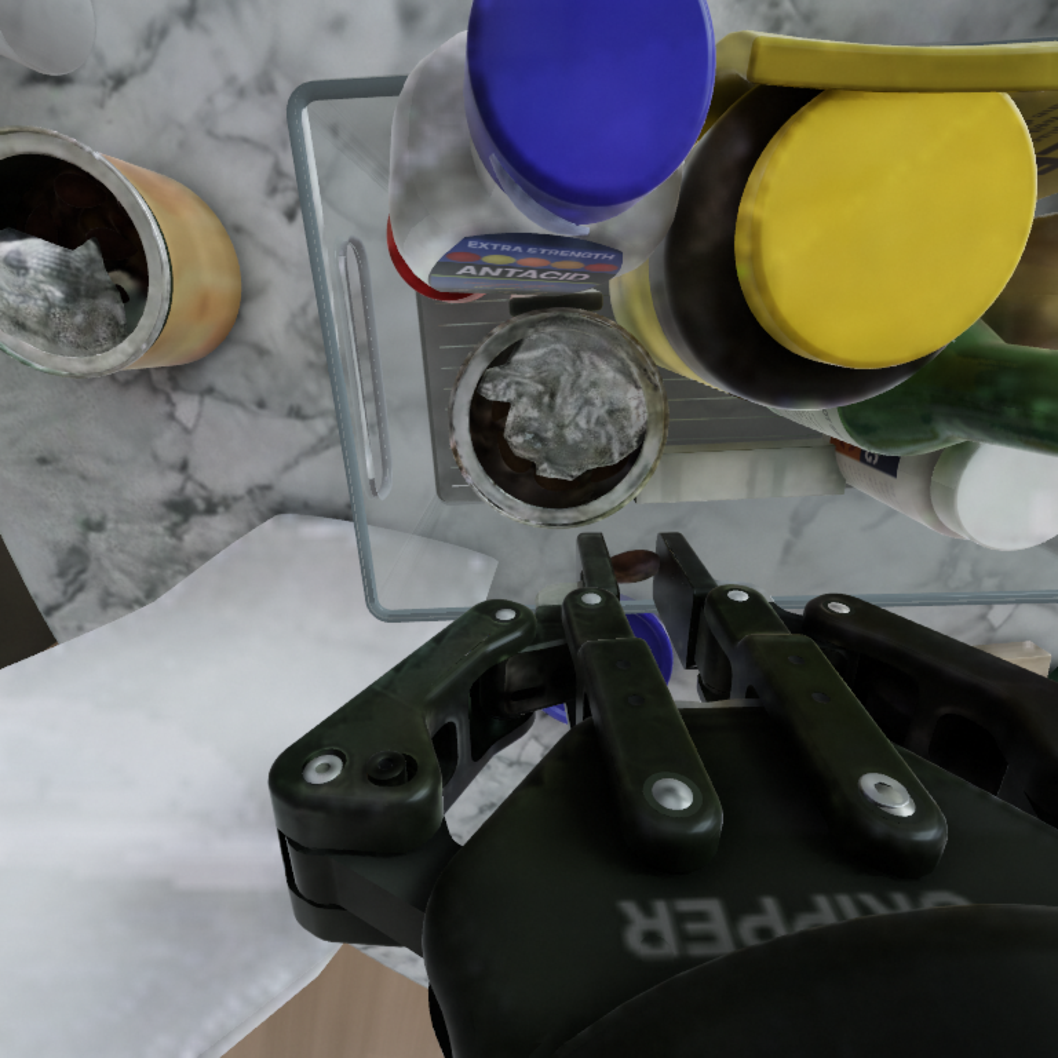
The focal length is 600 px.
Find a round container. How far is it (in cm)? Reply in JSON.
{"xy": [602, 380], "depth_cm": 23.4}
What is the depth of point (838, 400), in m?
0.151
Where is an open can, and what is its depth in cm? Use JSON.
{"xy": [179, 244], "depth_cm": 23.4}
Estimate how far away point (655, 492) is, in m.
0.288
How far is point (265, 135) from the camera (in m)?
0.261
